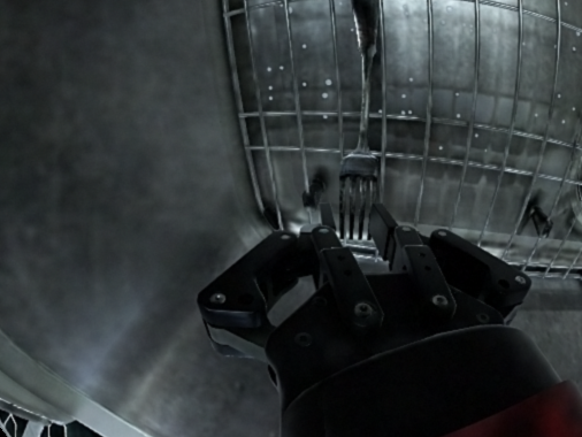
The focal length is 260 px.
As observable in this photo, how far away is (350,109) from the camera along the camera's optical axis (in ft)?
0.56

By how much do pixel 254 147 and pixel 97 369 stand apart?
0.611 feet

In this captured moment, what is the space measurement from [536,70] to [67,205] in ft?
0.93

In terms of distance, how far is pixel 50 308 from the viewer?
8.6 cm

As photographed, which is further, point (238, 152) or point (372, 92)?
point (238, 152)

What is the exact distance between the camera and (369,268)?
0.706 feet

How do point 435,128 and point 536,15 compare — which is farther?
point 435,128

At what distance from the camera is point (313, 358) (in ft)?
0.21

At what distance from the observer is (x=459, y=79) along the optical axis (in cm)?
13.0

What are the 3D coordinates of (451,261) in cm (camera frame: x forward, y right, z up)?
(11.8, 8.3, -2.4)

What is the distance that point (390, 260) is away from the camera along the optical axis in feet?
0.43

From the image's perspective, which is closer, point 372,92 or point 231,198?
point 372,92

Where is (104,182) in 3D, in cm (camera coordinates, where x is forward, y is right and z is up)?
(10.9, -9.5, 1.7)

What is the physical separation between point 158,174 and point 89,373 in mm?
128

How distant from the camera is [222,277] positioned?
0.307ft

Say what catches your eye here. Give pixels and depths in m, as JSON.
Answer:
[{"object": "wire grid", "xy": [545, 223], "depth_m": 0.125}, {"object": "fork", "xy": [367, 33], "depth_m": 0.123}]

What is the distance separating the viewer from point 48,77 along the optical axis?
67 millimetres

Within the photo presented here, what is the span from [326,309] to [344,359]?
0.02 meters
